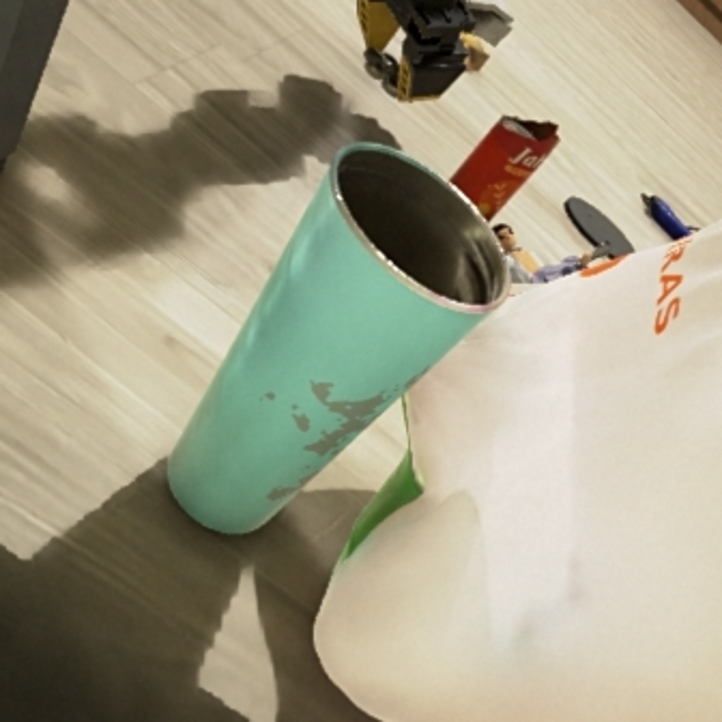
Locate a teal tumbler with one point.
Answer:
[286, 366]

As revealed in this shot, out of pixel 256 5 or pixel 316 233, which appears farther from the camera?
pixel 256 5

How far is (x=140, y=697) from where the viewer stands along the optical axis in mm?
373

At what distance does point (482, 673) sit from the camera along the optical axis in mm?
350

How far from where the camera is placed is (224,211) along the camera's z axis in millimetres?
644

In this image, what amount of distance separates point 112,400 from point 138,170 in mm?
213

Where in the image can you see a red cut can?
[499,179]

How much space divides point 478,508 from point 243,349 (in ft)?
0.428

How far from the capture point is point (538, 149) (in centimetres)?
76.7

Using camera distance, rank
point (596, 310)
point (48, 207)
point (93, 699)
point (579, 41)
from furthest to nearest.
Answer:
point (579, 41) > point (48, 207) > point (596, 310) > point (93, 699)

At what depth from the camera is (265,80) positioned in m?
0.806

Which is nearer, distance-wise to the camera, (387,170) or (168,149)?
(387,170)

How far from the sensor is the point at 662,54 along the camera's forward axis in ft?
6.402

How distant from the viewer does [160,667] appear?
38.8cm

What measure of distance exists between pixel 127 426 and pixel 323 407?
14.9cm

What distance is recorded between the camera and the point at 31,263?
0.504m

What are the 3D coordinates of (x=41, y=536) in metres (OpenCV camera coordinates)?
(-0.154, 0.086, 0.398)

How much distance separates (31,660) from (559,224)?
2.643ft

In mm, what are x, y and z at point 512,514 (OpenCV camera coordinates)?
(66, 68, 356)
